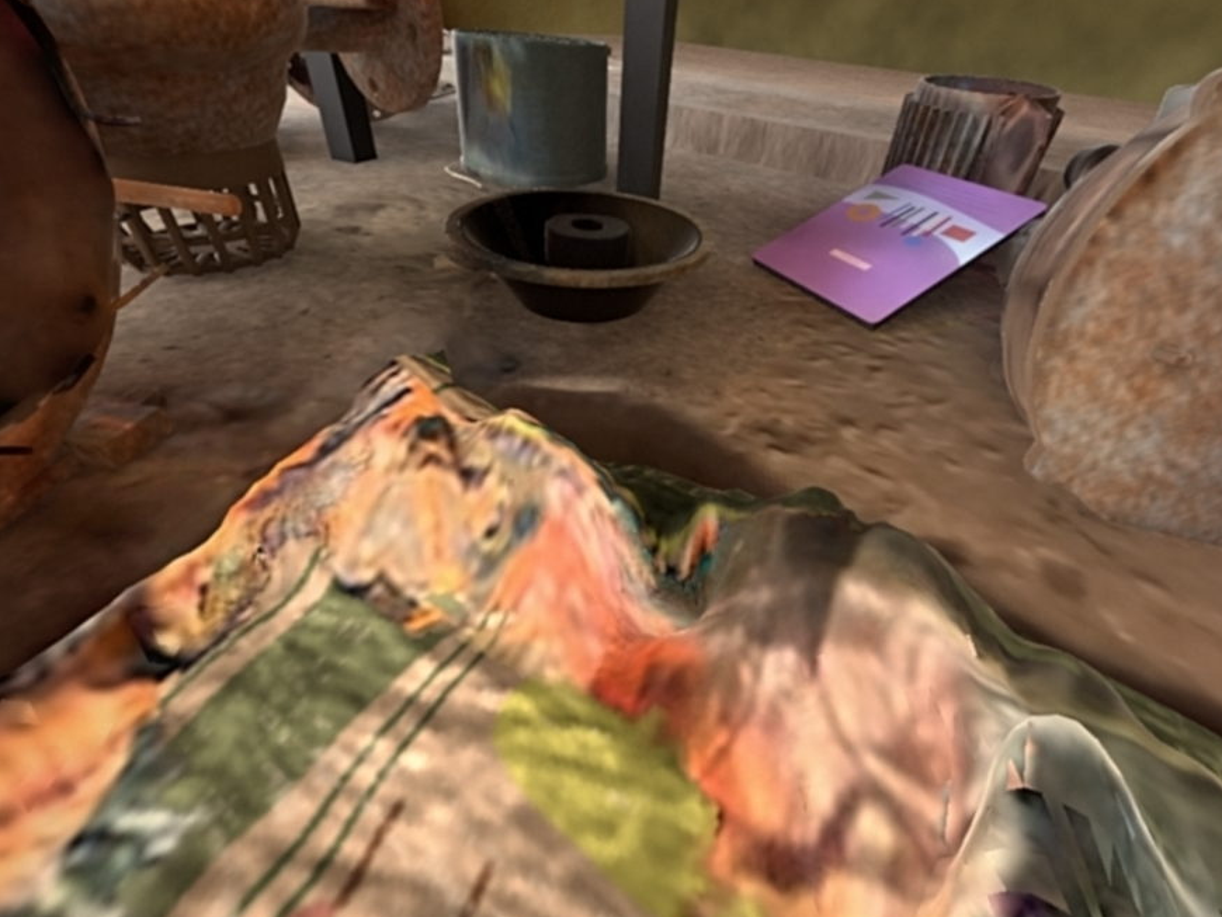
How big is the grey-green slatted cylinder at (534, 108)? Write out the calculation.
Physical size ≈ 20.8 cm
Opposite edges: (458, 108), (606, 108)
Size in pixels = 606 - 458 = 148 px
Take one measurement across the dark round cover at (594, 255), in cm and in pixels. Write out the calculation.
Physical size ≈ 19.0 cm
Opposite edges: (458, 255), (711, 255)
Size in pixels = 711 - 458 = 253 px
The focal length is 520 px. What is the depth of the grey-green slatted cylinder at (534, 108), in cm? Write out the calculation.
Depth = focal length × physical size / size in pixels = 520 × 20.8 / 148 = 73.1 cm
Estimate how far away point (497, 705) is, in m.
0.192
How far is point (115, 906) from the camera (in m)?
0.143
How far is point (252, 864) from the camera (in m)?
0.152
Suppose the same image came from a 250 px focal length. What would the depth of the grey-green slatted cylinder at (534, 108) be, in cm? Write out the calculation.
Depth = focal length × physical size / size in pixels = 250 × 20.8 / 148 = 35.1 cm
